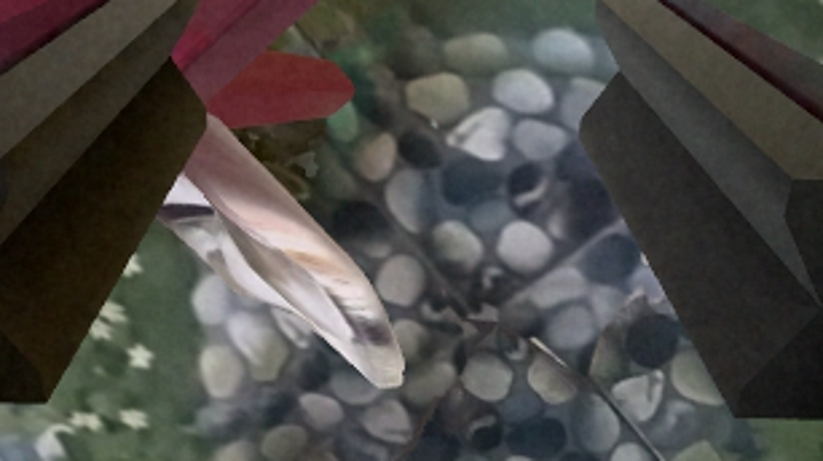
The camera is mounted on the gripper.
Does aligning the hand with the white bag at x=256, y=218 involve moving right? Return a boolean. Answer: false
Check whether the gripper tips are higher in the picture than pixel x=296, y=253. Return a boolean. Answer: True.
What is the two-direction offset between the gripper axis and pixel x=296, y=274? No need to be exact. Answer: 0.04 m left and 0.14 m down, then it's aligned.
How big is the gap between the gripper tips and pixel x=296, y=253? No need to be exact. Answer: 0.23 m in a straight line.
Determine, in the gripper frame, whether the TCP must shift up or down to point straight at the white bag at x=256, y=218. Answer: In the end effector's frame, the vertical direction toward the white bag at x=256, y=218 is down.
